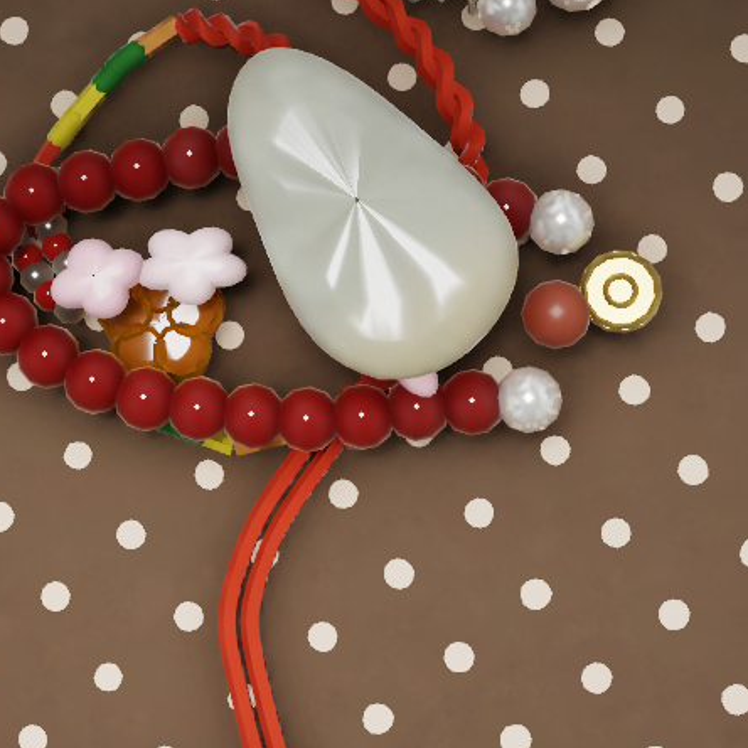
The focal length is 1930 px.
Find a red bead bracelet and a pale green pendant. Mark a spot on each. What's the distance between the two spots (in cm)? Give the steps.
Red bead bracelet: at (24, 189), depth ≈ 23.4 cm
Pale green pendant: at (363, 197), depth ≈ 22.2 cm
Gap in the image plane ≈ 4.1 cm
Depth gap = 23.4 - 22.2 = 1.2 cm
Straight-line distance = sqrt(gap in the image plane^2 + depth gap^2) = sqrt(4.1^2 + 1.2^2) = 4.3 cm
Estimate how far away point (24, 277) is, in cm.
24.2
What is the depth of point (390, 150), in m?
0.224
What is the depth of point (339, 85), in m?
0.225
